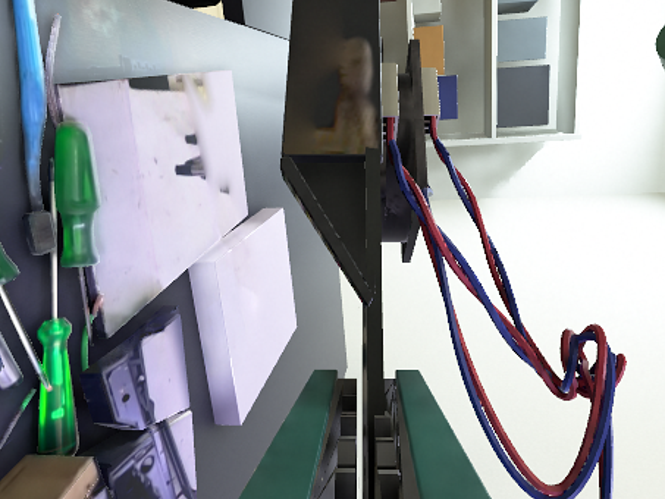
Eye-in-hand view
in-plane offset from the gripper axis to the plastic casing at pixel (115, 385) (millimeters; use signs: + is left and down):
+163, +66
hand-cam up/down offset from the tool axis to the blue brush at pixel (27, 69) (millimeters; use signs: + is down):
-128
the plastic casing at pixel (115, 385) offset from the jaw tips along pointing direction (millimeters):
236
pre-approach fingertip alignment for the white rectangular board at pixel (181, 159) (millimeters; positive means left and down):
+173, -99
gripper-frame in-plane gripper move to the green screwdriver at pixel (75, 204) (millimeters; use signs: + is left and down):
+182, -50
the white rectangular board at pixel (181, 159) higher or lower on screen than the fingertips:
higher
